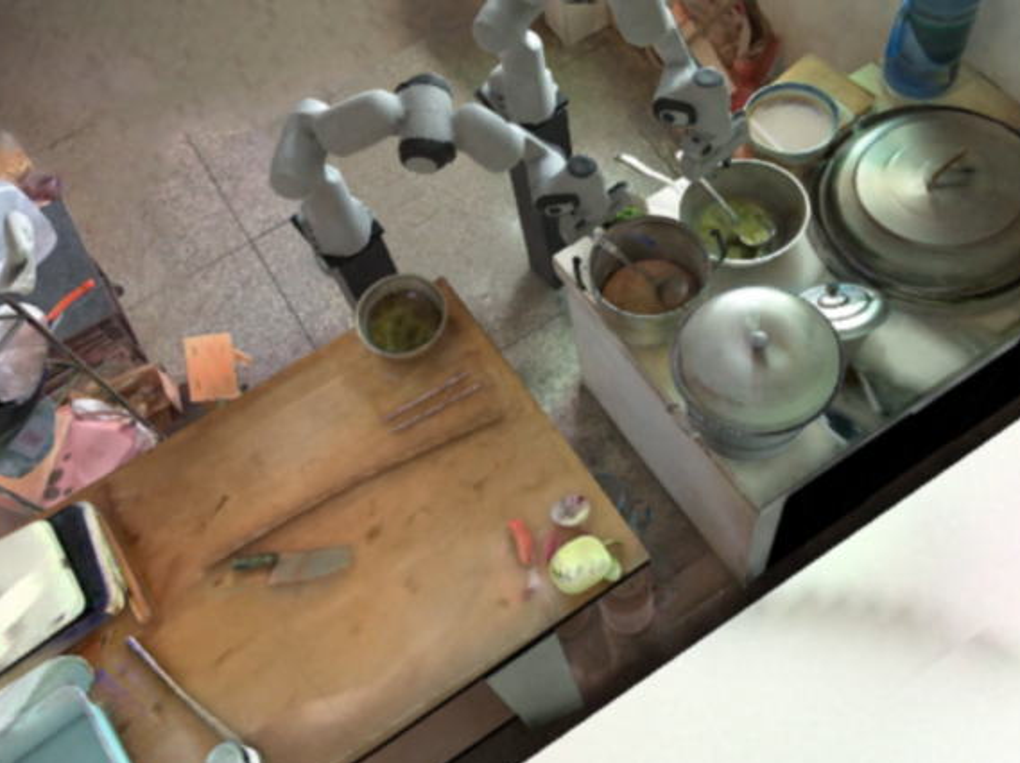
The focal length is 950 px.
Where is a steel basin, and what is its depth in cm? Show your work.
Location: (411, 310)
Edges: (353, 316), (446, 316)
Span in the image = 446 − 353 = 93 px
True span ≈ 22.2 cm
Distance = focal length × true span / span in the image = 950 × 22.2 / 93 = 226.8 cm
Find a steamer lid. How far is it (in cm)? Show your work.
Location: (739, 344)
Edges: (676, 359), (838, 359)
Span in the image = 838 − 676 = 162 px
True span ≈ 32.8 cm
Distance = focal length × true span / span in the image = 950 × 32.8 / 162 = 192.3 cm
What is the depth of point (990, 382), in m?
2.533
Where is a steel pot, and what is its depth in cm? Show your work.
Location: (628, 310)
Edges: (600, 316), (699, 235)
Span in the image = √((699 − 600)² + (316 − 235)²) = 128 px
True span ≈ 30.8 cm
Distance = focal length × true span / span in the image = 950 × 30.8 / 128 = 228.6 cm
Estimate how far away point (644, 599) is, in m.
2.457
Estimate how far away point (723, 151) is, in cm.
231.5
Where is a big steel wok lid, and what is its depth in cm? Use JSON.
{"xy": [961, 171], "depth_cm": 235.8}
